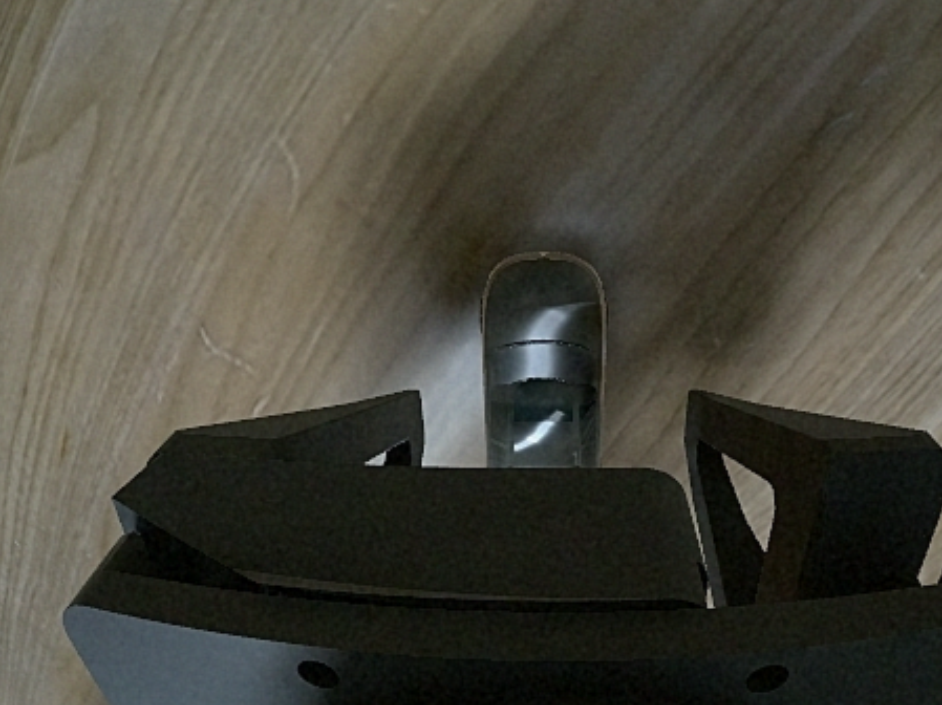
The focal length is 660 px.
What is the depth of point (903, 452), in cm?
7.6
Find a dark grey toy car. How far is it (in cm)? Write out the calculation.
Location: (561, 338)
Endpoints: (482, 359), (603, 359)
Size in pixels = 603 - 482 = 121 px
Real size ≈ 2.9 cm
Depth = focal length × real size / size in pixels = 660 × 2.9 / 121 = 15.8 cm
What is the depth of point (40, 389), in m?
0.178
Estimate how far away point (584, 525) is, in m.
0.066
